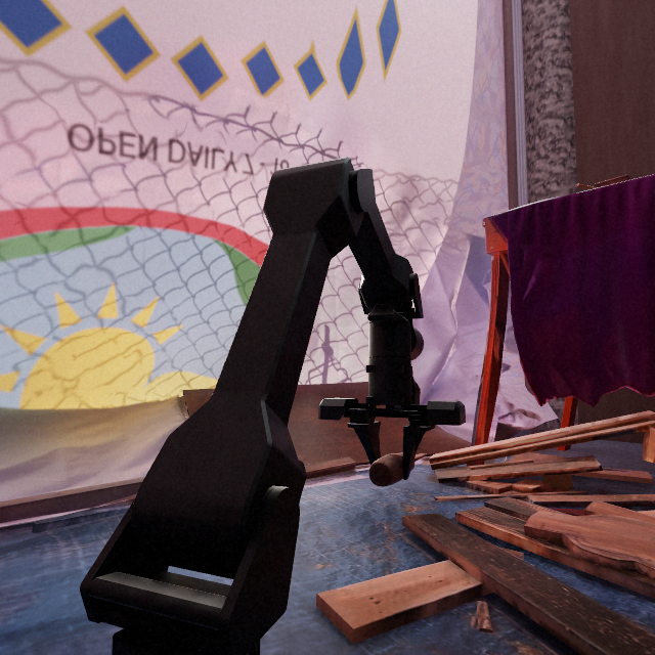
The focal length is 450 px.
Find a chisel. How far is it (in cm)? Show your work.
Position in the image: (388, 474)
Endpoints: (386, 455), (386, 486)
Span in pixels = 486 - 455 = 31 px
Actual span ≈ 4.0 cm
Depth = focal length * actual span / span in pixels = 450 * 4.0 / 31 = 58.1 cm
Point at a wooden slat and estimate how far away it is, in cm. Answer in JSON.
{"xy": [644, 477], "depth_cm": 77.9}
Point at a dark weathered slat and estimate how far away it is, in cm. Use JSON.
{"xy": [573, 622], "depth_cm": 30.6}
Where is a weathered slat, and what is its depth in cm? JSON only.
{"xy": [484, 523], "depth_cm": 53.6}
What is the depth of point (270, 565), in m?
0.213
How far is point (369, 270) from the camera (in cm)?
55.3
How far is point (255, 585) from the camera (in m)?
0.200
